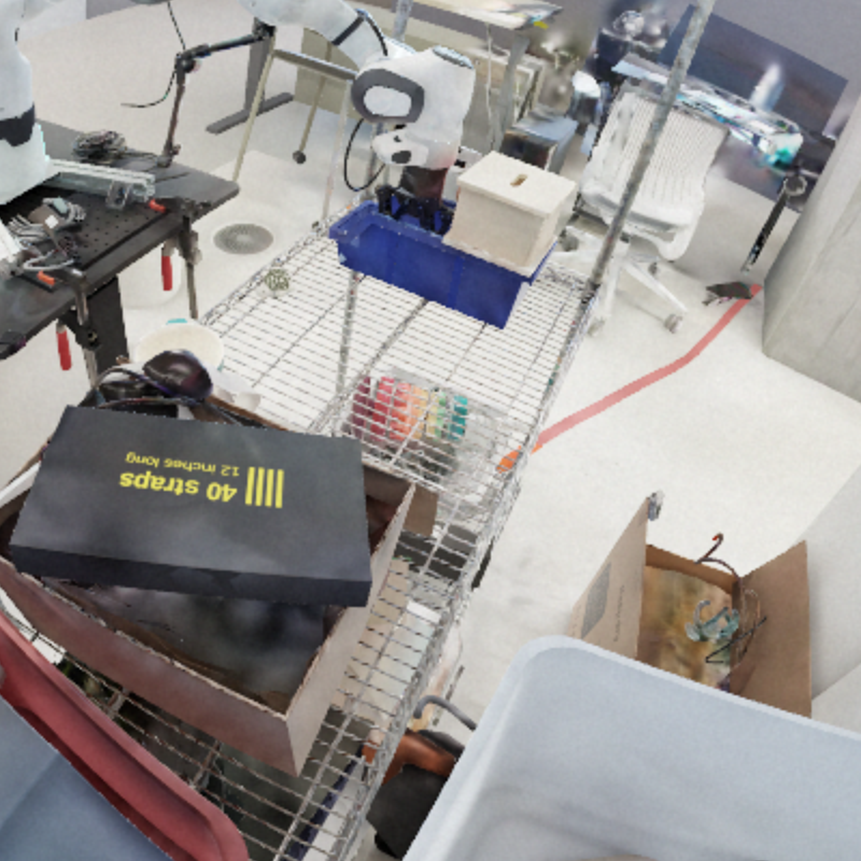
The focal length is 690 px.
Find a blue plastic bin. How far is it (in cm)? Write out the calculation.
Pixel: (438, 270)
Opposite edges: (336, 242), (531, 286)
Apparent size = √((531 − 336)² + (286 − 242)²) = 200 px
Actual size ≈ 34.1 cm
Depth = focal length × actual size / apparent size = 690 × 34.1 / 200 = 117.6 cm
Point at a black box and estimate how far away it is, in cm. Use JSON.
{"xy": [212, 543], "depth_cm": 43.2}
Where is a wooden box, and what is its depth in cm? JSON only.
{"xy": [491, 203], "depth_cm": 97.3}
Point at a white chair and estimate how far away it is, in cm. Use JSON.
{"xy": [685, 134], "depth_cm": 205.6}
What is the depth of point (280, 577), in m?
0.43
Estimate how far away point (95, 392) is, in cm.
55.6
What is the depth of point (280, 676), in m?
0.47
